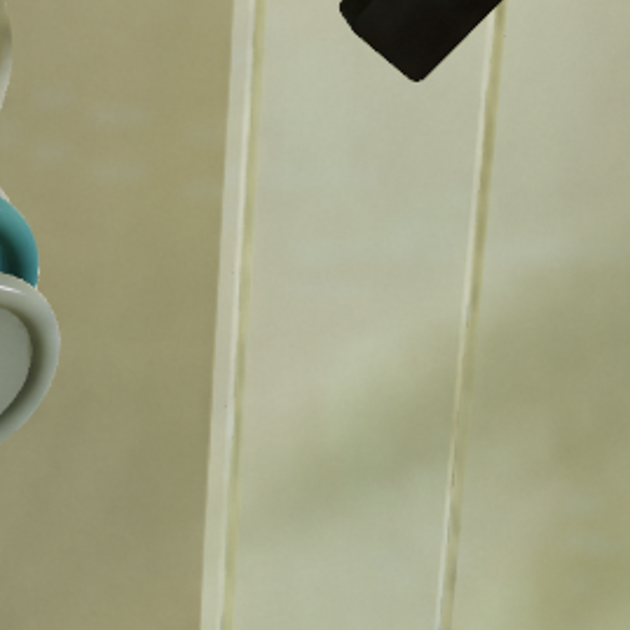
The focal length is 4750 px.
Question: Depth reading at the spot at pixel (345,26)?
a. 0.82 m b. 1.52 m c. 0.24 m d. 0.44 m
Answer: b

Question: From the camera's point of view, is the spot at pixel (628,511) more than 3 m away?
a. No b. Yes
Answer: a

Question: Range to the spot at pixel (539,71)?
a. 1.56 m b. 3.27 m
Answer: a

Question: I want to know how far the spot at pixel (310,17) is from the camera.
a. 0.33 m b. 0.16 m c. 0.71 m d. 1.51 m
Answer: d

